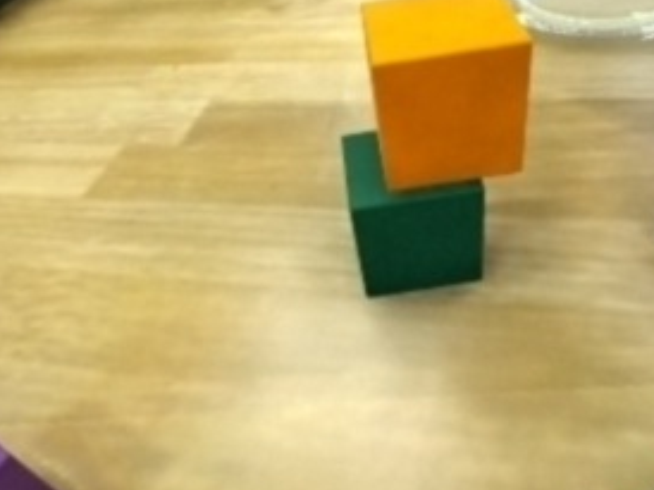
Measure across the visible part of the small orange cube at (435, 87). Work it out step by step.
Real size ≈ 2.6 cm
Opposite edges: (372, 97), (529, 73)
Size in the image = √((529 − 372)² + (97 − 73)²) = 159 px
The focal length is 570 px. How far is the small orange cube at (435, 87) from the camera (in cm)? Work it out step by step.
Depth = focal length × real size / size in the image = 570 × 2.6 / 159 = 9.3 cm
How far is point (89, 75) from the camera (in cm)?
22.2
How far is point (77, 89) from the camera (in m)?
0.215
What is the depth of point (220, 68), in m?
0.213
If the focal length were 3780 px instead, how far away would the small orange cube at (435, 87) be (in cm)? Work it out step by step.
Depth = focal length × real size / size in the image = 3780 × 2.6 / 159 = 61.8 cm
